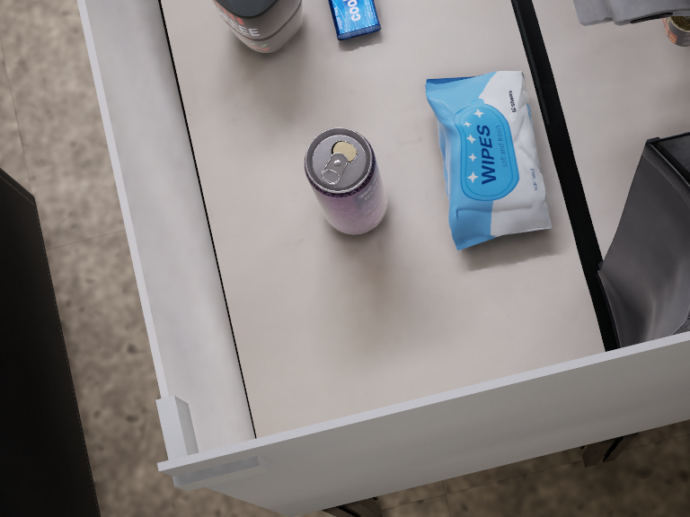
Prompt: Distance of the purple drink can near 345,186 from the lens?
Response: 1.33 m

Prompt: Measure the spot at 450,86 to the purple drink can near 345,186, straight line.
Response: 0.18 m

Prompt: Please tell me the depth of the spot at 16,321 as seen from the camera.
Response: 2.01 m

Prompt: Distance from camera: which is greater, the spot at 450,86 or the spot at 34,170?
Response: The spot at 34,170

